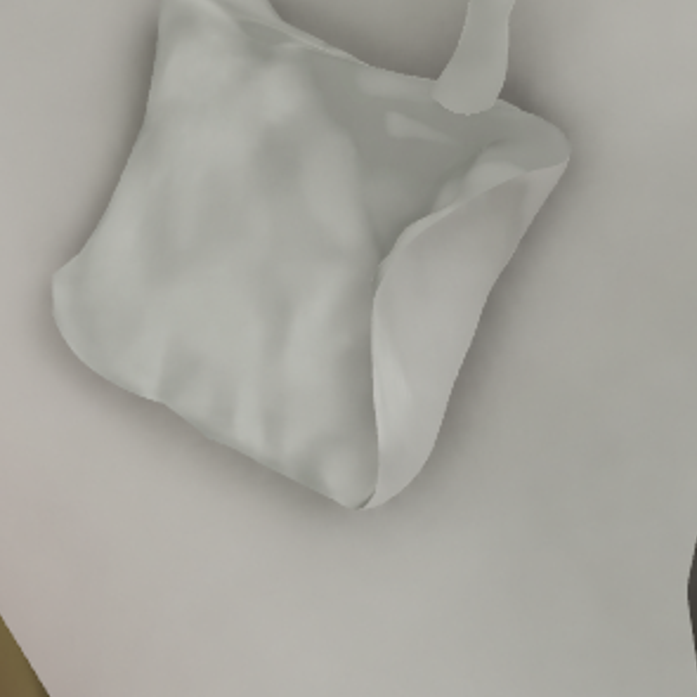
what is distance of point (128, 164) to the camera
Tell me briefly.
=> Looks like 0.308 m.
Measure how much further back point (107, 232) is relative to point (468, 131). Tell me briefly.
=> Approximately 0.042 m.
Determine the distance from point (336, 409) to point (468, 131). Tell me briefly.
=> Roughly 0.072 m in a straight line.
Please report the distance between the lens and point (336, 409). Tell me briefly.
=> Around 0.295 m.
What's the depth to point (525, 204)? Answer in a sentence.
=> That's 0.278 m.
